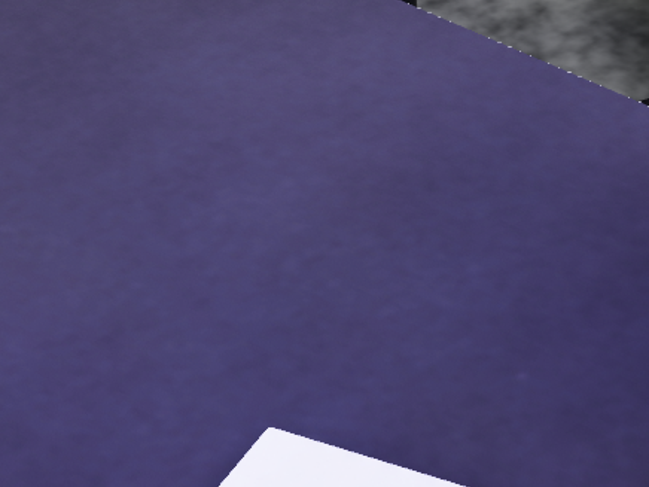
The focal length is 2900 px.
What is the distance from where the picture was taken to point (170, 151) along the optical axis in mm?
1019

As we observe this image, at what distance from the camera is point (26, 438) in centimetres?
89.8

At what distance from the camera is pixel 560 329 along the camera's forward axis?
92.3 centimetres

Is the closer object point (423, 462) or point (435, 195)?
point (423, 462)

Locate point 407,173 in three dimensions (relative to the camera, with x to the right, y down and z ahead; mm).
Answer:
(28, -24, 998)

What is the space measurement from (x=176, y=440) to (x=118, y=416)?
0.023 metres

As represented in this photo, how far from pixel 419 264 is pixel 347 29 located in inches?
5.88

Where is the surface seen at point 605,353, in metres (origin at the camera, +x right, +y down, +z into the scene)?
(0.088, 0.035, 0.912)

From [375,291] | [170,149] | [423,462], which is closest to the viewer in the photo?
[423,462]

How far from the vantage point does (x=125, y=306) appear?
3.114ft

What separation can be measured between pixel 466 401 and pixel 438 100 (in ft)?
0.553

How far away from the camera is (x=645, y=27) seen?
2440 mm

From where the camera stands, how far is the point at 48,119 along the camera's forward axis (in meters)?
1.041

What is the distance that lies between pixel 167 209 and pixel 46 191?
0.148ft

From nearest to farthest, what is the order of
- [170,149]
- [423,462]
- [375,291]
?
[423,462]
[375,291]
[170,149]

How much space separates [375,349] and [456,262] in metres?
0.051

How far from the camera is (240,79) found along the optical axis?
3.456 ft

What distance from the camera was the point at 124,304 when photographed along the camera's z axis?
3.116ft

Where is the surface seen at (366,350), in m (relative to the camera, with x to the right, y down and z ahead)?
(0.013, 0.034, 0.921)

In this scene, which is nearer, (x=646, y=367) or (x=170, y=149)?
(x=646, y=367)

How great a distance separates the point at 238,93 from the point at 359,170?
0.224ft

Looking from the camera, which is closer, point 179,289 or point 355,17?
point 179,289

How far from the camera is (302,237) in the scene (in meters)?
0.973
